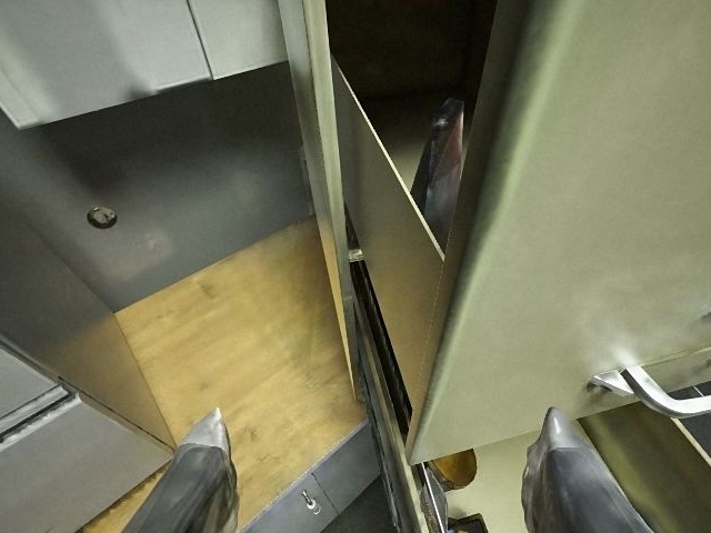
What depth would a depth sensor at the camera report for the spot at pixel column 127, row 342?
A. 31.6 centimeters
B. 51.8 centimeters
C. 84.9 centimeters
C
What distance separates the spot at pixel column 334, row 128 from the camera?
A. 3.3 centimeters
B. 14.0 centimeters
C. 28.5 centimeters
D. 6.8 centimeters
C
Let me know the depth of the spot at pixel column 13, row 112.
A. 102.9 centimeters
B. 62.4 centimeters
B
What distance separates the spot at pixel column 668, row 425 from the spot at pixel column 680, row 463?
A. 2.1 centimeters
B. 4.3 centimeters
B
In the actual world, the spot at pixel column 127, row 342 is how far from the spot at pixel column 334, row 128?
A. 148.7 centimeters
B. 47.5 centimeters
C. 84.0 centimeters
C
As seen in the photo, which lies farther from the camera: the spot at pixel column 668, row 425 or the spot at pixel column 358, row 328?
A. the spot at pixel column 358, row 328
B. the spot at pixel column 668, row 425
A
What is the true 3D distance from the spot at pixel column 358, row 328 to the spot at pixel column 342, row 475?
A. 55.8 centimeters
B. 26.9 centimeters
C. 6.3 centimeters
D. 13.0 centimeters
A
